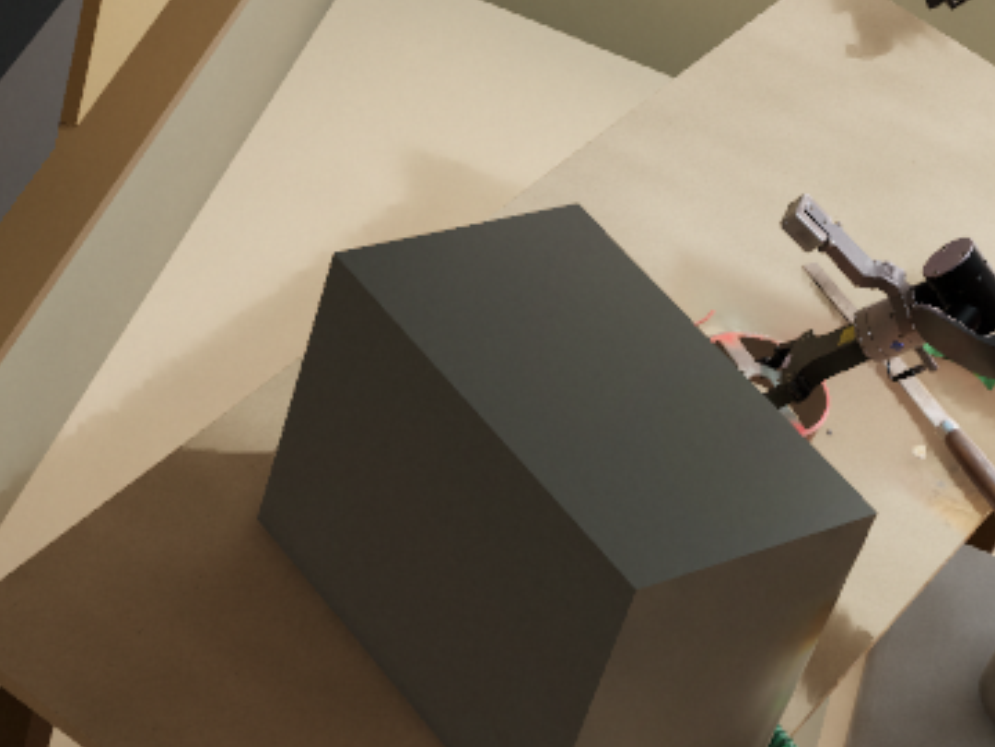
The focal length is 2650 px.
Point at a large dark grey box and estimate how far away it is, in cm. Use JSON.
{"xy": [606, 485], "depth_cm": 211.7}
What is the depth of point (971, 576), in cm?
344.8
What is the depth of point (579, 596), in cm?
210.3
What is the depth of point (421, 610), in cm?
227.7
